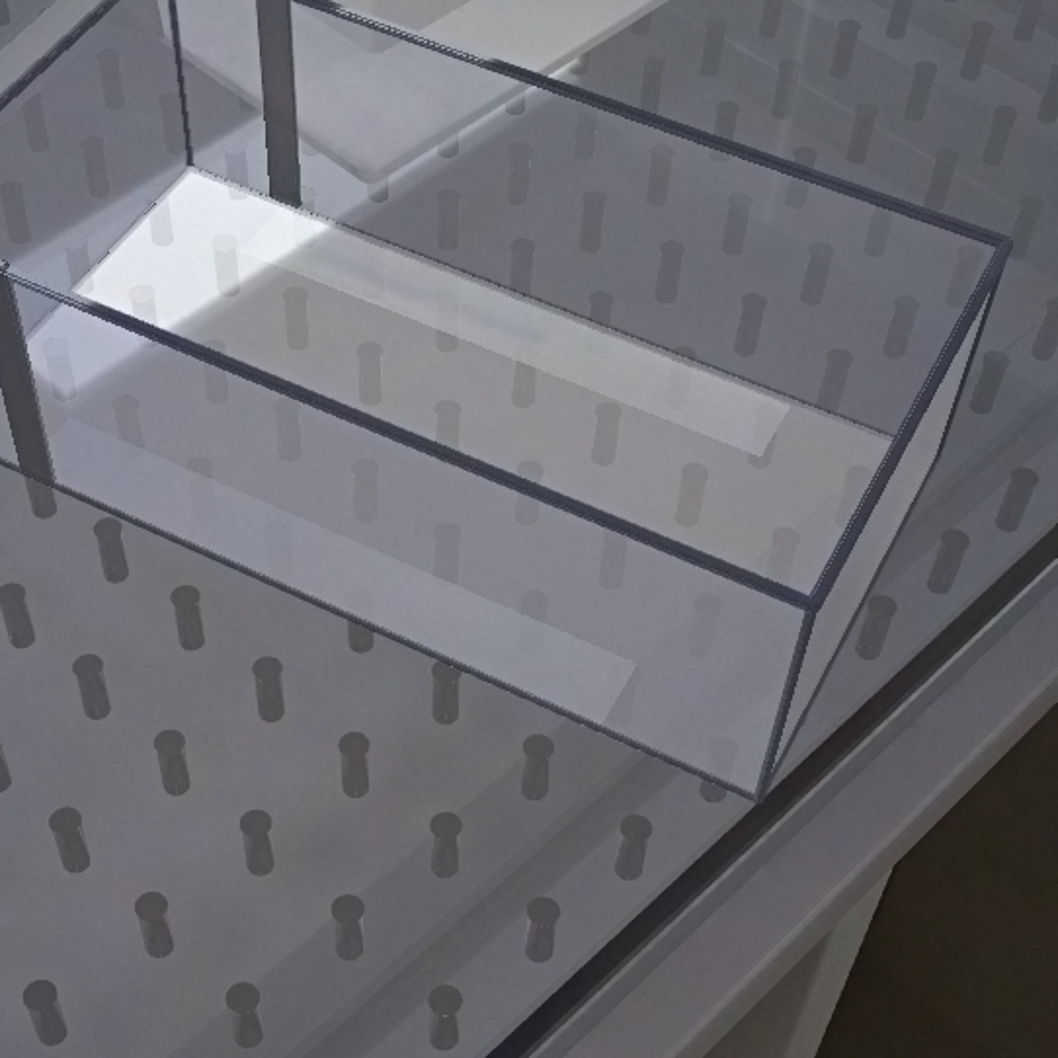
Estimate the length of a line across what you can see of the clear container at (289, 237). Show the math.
Actual size ≈ 12.0 cm
Opposite edges: (274, 587), (509, 62)
Apparent size = √((509 - 274)² + (587 - 62)²) = 575 px
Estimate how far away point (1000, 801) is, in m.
1.255
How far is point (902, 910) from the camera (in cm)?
120.5
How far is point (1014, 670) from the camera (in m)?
0.442
